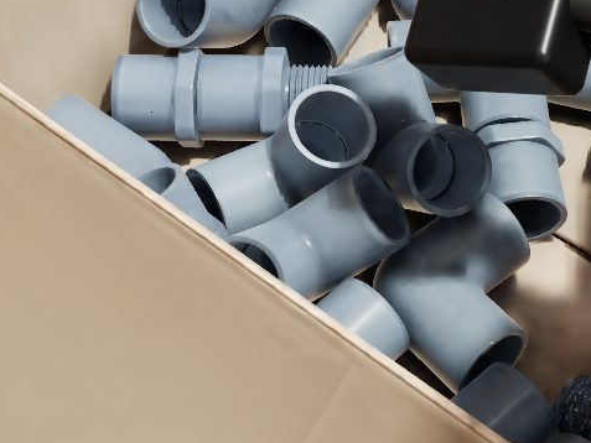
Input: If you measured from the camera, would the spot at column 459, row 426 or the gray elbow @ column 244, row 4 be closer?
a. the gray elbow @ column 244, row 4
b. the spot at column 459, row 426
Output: b. the spot at column 459, row 426
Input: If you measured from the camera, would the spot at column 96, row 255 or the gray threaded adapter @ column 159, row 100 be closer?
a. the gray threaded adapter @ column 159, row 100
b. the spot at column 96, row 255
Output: b. the spot at column 96, row 255
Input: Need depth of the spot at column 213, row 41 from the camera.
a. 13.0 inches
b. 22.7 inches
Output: b. 22.7 inches
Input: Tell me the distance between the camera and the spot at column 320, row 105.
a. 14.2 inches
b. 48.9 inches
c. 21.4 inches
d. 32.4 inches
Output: c. 21.4 inches
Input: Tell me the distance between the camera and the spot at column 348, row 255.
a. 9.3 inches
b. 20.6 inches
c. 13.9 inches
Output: b. 20.6 inches
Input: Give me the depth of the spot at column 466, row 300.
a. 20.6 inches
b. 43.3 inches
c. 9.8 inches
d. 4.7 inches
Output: a. 20.6 inches
